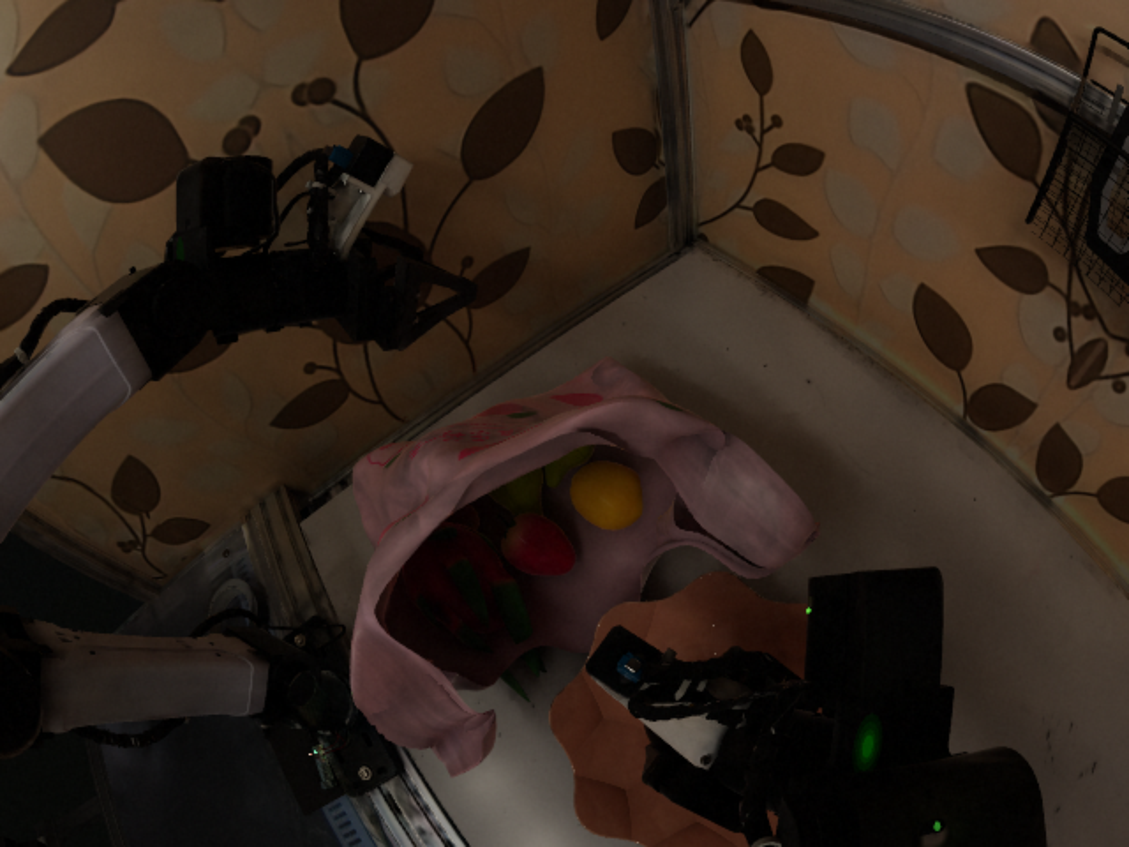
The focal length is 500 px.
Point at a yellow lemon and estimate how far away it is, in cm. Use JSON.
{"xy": [614, 498], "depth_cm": 45.0}
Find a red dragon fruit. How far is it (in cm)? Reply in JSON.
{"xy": [447, 560], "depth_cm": 41.7}
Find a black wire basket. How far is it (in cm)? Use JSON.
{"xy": [1041, 193], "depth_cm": 17.3}
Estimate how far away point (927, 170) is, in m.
0.361
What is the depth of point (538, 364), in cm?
63.7
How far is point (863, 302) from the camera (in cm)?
54.8
